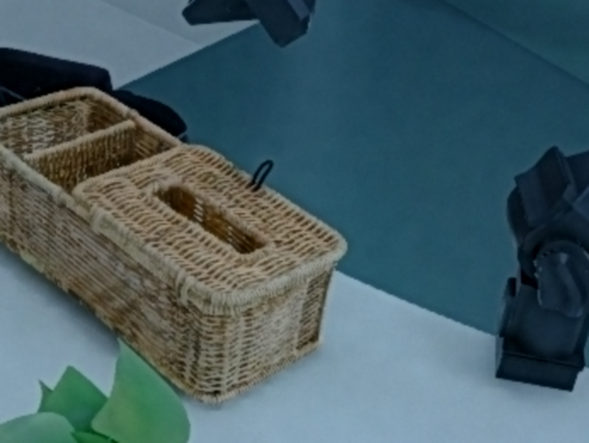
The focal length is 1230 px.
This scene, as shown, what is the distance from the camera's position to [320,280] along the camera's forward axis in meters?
0.930

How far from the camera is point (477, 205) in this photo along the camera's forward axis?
2.643 metres

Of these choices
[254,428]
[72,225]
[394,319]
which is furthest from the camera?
[394,319]

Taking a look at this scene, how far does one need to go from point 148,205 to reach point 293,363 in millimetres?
163

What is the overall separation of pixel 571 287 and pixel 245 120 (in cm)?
197.0

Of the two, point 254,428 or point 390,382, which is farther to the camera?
point 390,382

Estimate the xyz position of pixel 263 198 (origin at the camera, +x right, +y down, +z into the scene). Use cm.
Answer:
(-2.4, -1.7, 95.1)

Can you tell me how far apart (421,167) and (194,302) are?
6.344ft

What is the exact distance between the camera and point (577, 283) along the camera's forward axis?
88.4 centimetres

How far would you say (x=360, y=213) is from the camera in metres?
2.550

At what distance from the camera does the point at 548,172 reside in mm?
896

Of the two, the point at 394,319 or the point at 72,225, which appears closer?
the point at 72,225

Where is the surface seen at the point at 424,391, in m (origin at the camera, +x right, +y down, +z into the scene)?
(0.100, 0.130, 0.937)

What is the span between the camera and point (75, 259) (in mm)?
952

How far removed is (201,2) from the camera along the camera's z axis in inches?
32.33

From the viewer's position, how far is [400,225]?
99.75 inches

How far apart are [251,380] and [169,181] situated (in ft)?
0.553
